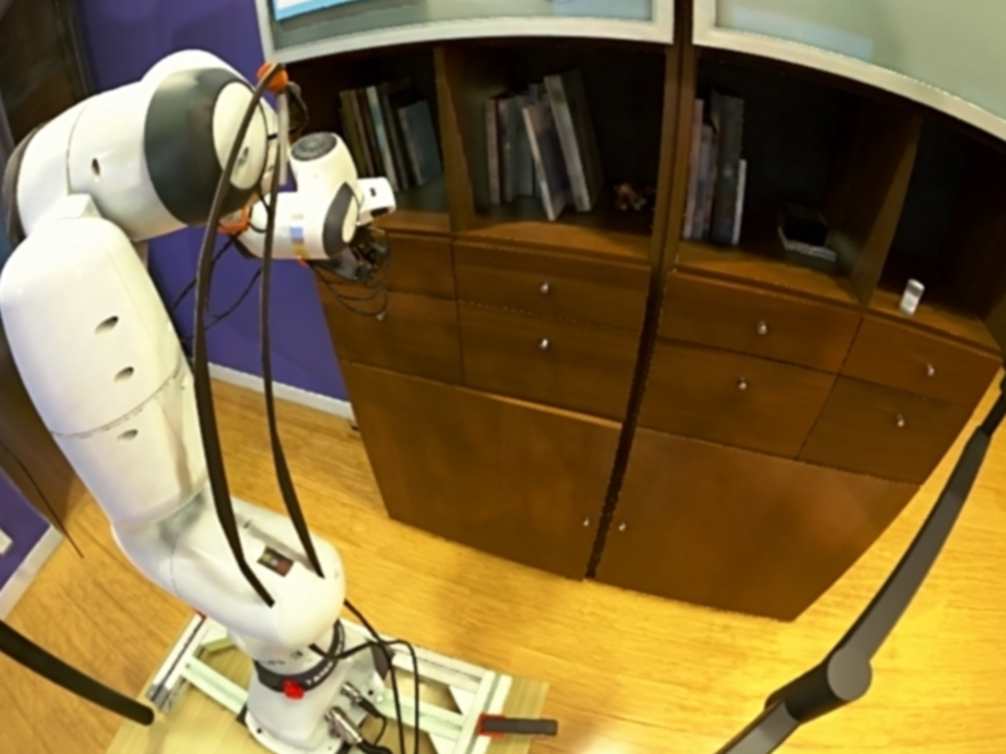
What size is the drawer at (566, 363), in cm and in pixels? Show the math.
Real size: about 34.6 cm
Edges: (461, 343), (632, 377)
Size in pixels = sqrt((632 - 461)^2 + (377 - 343)^2) = 174 px
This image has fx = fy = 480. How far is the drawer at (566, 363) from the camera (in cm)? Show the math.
Depth = focal length * real size / size in pixels = 480 * 34.6 / 174 = 95.4 cm
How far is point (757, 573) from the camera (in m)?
1.08
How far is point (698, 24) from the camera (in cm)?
45.9
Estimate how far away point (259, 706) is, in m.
0.47
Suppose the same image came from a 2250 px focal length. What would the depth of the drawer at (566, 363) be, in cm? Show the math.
Depth = focal length * real size / size in pixels = 2250 * 34.6 / 174 = 447.4 cm
